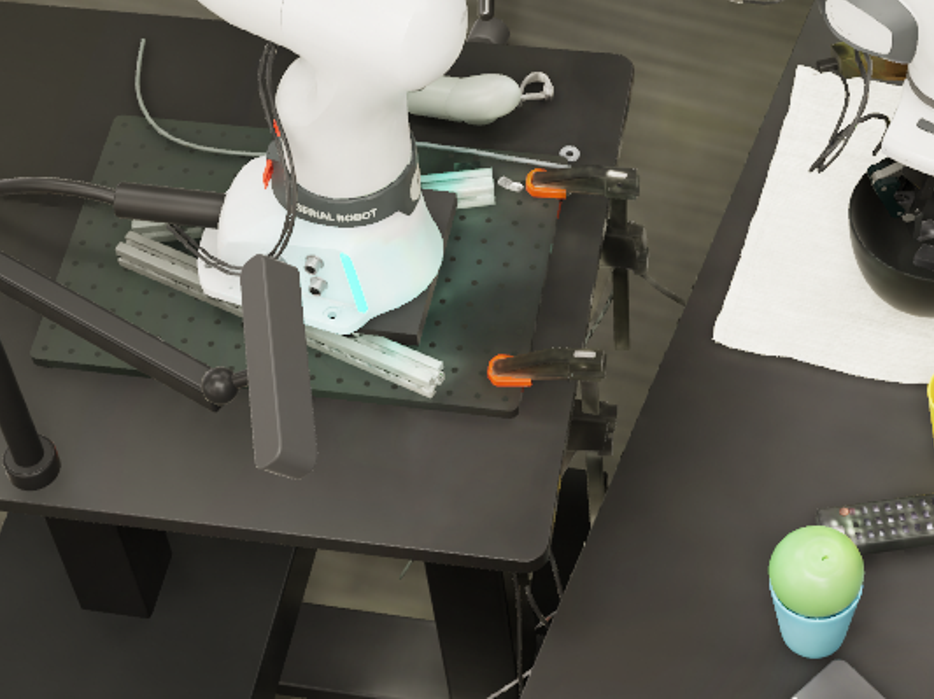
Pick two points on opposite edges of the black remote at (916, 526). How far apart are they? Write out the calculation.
Real size ~ 4.6 cm
Edges: (912, 496), (919, 546)
Size in pixels = sqrt((919 - 912)**2 + (546 - 496)**2) = 50 px
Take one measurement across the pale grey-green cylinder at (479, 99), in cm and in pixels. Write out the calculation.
Real size ~ 4.7 cm
Edges: (479, 75), (481, 124)
Size in pixels = sqrt((481 - 479)**2 + (124 - 75)**2) = 49 px
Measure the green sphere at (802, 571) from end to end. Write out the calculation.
Real size ~ 7.7 cm
Edges: (769, 571), (863, 571)
Size in pixels = 863 - 769 = 94 px
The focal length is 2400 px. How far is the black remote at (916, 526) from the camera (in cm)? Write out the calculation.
Depth = focal length * real size / size in pixels = 2400 * 4.6 / 50 = 220.8 cm
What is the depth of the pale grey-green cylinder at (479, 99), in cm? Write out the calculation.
Depth = focal length * real size / size in pixels = 2400 * 4.7 / 49 = 230.2 cm
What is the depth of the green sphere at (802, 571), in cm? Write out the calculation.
Depth = focal length * real size / size in pixels = 2400 * 7.7 / 94 = 196.6 cm
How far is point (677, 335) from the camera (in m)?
2.276
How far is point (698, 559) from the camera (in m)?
2.123
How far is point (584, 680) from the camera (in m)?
2.058
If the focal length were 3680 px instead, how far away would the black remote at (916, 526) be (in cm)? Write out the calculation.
Depth = focal length * real size / size in pixels = 3680 * 4.6 / 50 = 338.6 cm
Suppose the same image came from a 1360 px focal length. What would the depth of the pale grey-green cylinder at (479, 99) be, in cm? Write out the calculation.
Depth = focal length * real size / size in pixels = 1360 * 4.7 / 49 = 130.4 cm
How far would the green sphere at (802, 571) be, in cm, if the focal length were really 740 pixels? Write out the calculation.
Depth = focal length * real size / size in pixels = 740 * 7.7 / 94 = 60.6 cm
